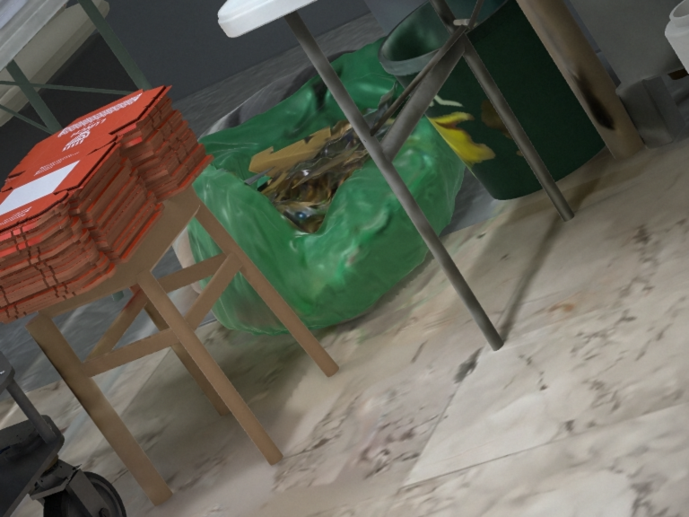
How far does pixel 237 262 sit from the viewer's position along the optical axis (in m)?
4.410

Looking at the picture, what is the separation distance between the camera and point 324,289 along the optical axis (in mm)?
4608

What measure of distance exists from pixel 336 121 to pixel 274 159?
0.233 metres

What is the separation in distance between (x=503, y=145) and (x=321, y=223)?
0.375 metres

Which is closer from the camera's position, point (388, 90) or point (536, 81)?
point (536, 81)

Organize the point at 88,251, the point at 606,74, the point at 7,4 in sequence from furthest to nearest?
the point at 7,4
the point at 606,74
the point at 88,251

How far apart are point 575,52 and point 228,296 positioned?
33.08 inches

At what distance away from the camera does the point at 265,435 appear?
14.107 ft

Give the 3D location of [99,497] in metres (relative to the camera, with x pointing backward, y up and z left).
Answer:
(-4.290, -0.403, 0.413)

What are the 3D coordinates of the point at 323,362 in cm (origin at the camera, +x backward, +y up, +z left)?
(-449.5, -18.3, 3.7)

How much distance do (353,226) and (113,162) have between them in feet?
1.882

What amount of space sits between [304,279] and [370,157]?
296mm

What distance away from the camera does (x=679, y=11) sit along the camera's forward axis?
12.327ft

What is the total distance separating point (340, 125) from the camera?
5.157 m

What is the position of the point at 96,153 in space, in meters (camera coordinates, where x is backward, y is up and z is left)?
(-4.199, 0.174, 0.409)

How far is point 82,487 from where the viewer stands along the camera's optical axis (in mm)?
4265

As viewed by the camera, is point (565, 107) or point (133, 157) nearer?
point (133, 157)

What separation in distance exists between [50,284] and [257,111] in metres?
1.427

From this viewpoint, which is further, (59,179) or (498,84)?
(498,84)

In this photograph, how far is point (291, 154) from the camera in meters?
4.998

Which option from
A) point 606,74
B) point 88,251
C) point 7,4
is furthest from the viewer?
point 7,4

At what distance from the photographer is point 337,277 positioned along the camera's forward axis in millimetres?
4579

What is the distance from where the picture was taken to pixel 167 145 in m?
4.288
